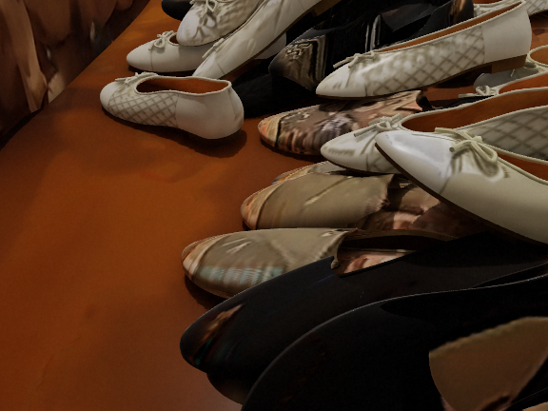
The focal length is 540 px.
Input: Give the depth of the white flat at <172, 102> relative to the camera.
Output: 62.0cm
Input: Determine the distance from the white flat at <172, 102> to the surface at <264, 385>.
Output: 43.1cm
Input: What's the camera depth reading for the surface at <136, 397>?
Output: 36.9cm
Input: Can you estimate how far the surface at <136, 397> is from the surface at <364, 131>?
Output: 27.8cm
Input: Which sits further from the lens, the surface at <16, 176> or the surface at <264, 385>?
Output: the surface at <16, 176>
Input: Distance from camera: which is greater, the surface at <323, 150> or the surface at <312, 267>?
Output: the surface at <323, 150>
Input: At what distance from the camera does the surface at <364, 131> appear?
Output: 46.7cm
